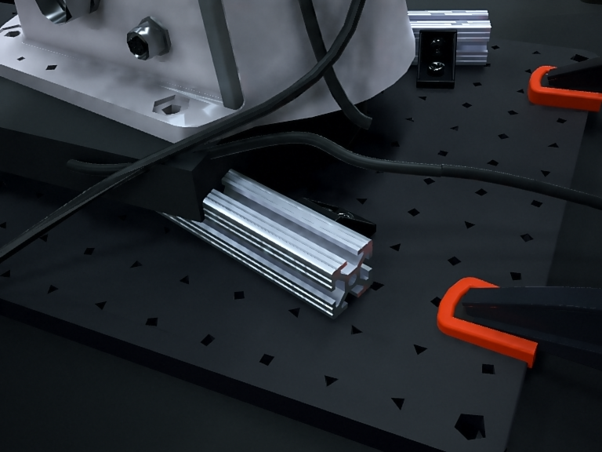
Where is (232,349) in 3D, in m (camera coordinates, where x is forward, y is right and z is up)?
(0.257, -0.026, -0.047)

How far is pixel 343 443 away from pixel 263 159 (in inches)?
5.58

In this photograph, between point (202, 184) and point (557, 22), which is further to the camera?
point (557, 22)

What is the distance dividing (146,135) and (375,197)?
0.358ft

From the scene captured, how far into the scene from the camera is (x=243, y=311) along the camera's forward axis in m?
0.27

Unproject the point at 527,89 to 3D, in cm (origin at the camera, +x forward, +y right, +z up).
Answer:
(39.2, 13.0, 7.8)

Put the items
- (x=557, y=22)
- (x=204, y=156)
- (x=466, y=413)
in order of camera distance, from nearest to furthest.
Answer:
(x=466, y=413) < (x=204, y=156) < (x=557, y=22)

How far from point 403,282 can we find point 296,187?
8.1 centimetres

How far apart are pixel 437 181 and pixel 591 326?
11.9cm

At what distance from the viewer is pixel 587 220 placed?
12.64 inches

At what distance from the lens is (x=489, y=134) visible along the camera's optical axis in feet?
1.18

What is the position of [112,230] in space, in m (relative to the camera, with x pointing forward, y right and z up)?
(0.315, -0.087, -0.002)

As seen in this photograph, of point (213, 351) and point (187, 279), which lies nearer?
point (213, 351)

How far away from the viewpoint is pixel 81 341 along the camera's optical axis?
0.914ft

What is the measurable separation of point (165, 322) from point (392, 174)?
13.5cm

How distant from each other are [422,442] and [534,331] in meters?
0.06

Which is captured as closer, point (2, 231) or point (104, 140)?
point (104, 140)

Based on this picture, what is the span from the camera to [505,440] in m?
0.22

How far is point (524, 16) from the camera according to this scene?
49.6 centimetres

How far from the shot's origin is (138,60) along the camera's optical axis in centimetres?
31.1

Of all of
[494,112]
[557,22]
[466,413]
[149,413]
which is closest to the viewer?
[466,413]

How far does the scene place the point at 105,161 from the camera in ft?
0.95

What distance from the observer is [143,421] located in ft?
0.82
